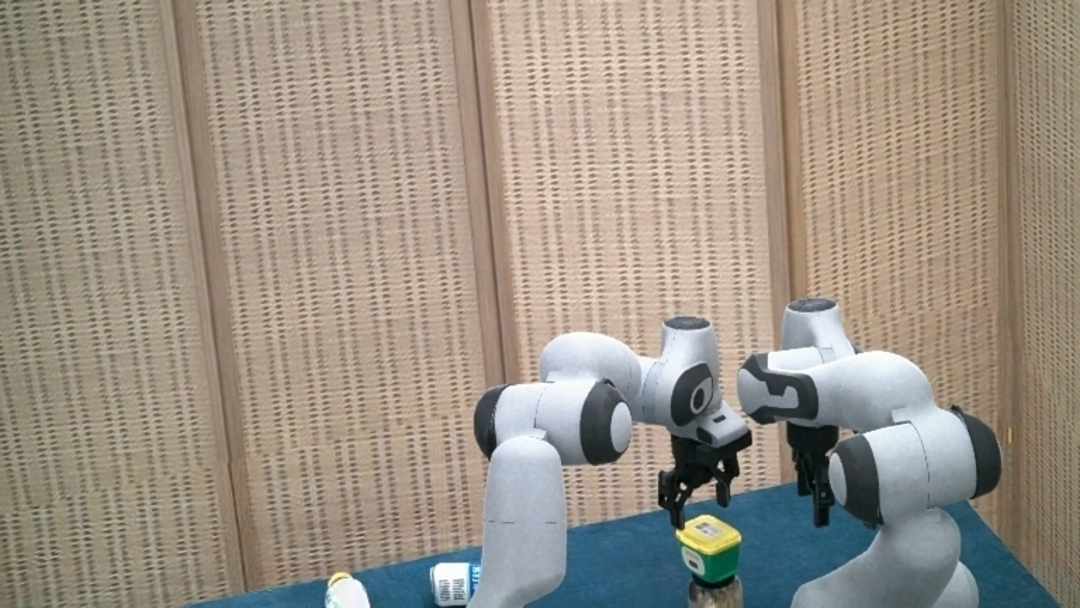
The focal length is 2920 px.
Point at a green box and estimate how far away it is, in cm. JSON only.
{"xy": [709, 552], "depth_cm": 444.4}
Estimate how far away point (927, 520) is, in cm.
367.0
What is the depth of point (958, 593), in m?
3.91
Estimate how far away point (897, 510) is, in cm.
365.2
